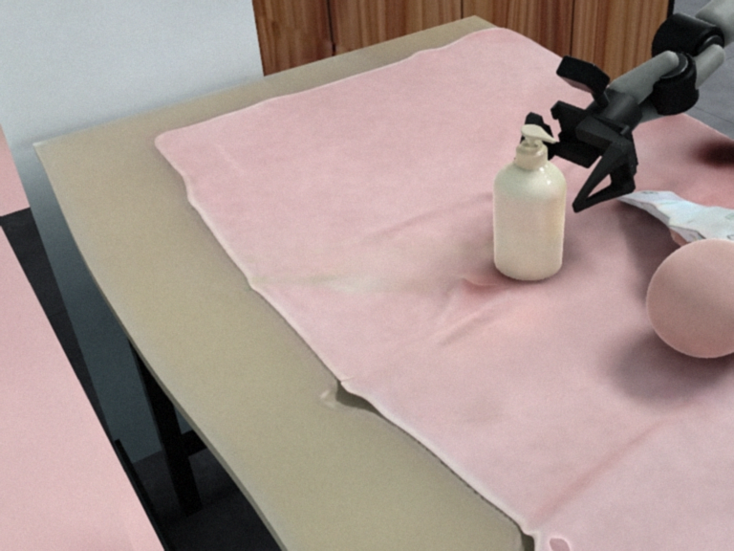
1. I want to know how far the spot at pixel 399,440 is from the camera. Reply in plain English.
0.805 meters.
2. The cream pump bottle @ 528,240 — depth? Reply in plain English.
Looks like 0.947 meters.
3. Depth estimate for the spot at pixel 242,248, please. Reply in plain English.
It's 1.082 meters away.
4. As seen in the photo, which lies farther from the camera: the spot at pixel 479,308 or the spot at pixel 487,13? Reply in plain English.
The spot at pixel 487,13 is further.
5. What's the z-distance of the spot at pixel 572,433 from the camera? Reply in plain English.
Its depth is about 0.794 meters.
